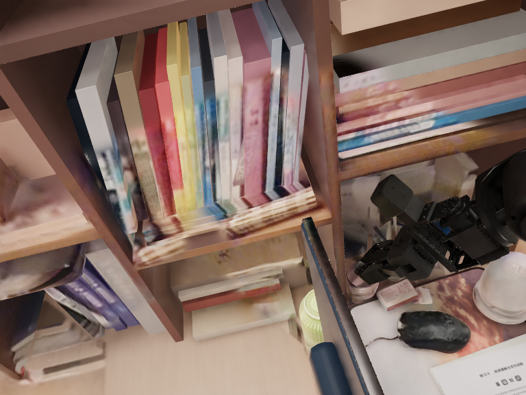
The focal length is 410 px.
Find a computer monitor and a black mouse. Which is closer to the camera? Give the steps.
Computer monitor: pixel (349, 369), depth ~ 37.4 cm
Black mouse: pixel (446, 328), depth ~ 71.7 cm
Depths: 37.4 < 71.7
Closer to the camera: computer monitor
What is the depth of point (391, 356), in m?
0.74
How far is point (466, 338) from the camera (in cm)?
71.6
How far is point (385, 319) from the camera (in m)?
0.79
